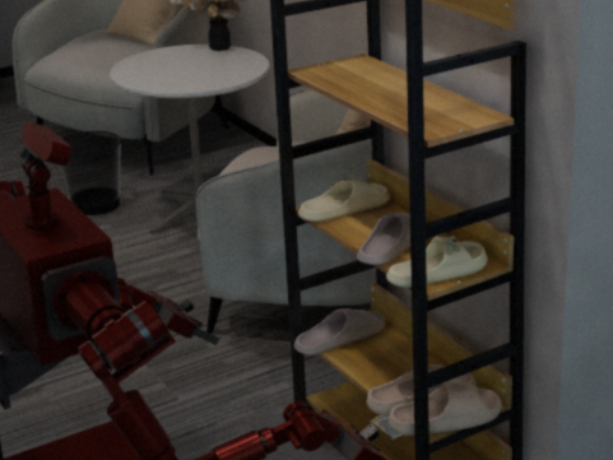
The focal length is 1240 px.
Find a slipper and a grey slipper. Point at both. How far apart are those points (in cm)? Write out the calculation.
Slipper: at (464, 254), depth ≈ 282.9 cm
Grey slipper: at (394, 231), depth ≈ 302.7 cm
Gap across the image ≈ 16.7 cm
Depth gap = 302.7 − 282.9 = 19.8 cm
Distance = √(gap across the image² + depth gap²) = √(16.7² + 19.8²) = 25.9 cm
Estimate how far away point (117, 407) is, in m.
2.242
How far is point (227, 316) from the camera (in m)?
4.056
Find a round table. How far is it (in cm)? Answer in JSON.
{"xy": [201, 91], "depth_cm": 428.4}
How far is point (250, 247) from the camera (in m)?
3.736
